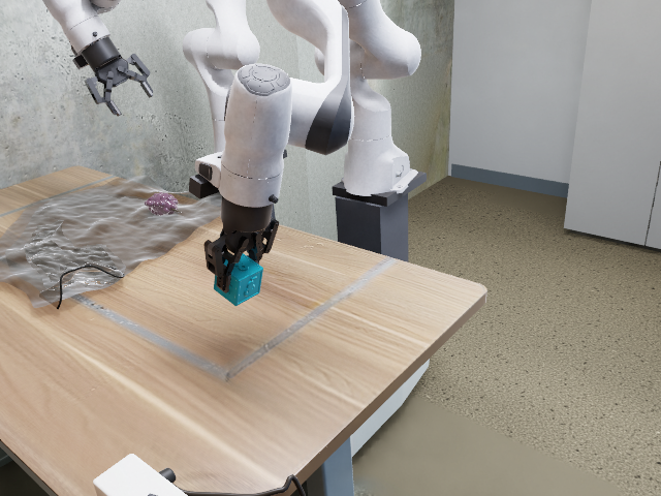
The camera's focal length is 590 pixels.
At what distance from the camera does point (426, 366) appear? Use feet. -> The depth is 7.0 feet.
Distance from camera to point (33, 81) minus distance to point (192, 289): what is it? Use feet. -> 2.1 feet behind.
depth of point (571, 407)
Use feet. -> 6.6 feet, roughly.
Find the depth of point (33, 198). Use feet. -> The depth is 5.5 feet.
